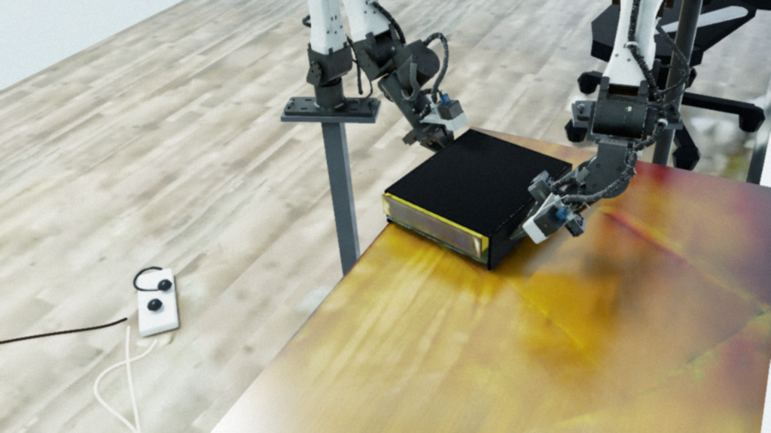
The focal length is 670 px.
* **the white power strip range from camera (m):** 2.05
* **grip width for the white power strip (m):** 0.11
